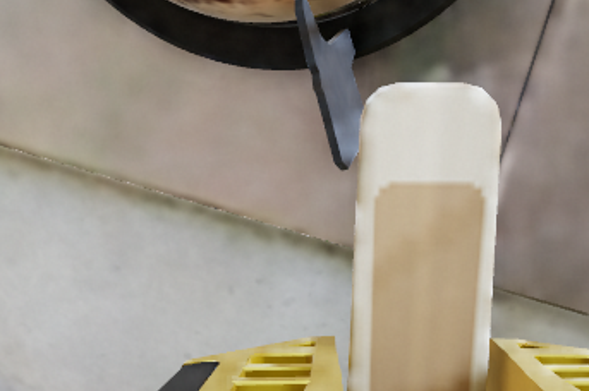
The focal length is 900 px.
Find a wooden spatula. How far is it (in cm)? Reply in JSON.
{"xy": [400, 234], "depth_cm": 15.1}
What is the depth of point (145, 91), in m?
0.352
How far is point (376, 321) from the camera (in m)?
0.158
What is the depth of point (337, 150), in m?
0.282
